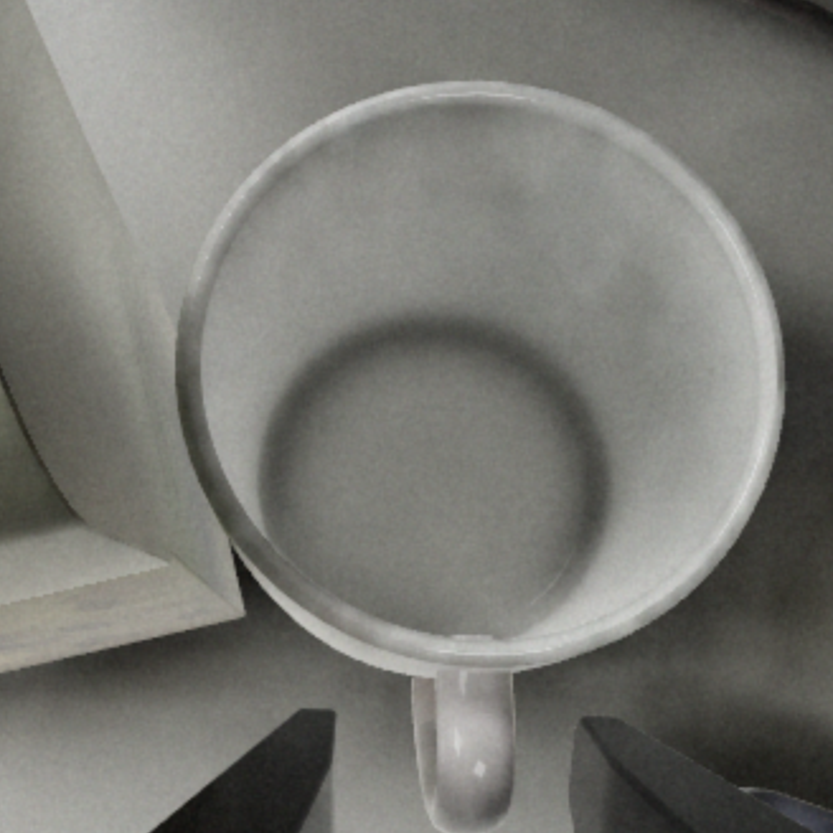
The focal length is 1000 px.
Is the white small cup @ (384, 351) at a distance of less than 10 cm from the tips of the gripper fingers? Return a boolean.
true

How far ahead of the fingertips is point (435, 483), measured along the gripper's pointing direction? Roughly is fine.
5 cm

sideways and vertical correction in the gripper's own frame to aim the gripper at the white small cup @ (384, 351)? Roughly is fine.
left by 1 cm, up by 4 cm

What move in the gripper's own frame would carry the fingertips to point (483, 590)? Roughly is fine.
right by 1 cm, up by 0 cm, forward by 4 cm

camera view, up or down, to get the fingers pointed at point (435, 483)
up

